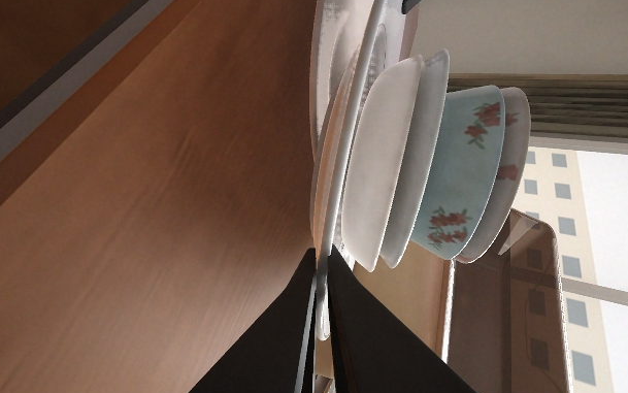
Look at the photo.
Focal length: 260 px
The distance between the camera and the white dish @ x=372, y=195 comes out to 131 mm.
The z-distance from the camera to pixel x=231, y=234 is 156 mm.
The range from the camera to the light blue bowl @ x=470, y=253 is 152 mm.
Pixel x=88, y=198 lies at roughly 84 mm from the camera.
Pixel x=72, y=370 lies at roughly 89 mm from the camera.
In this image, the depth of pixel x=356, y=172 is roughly 138 mm.
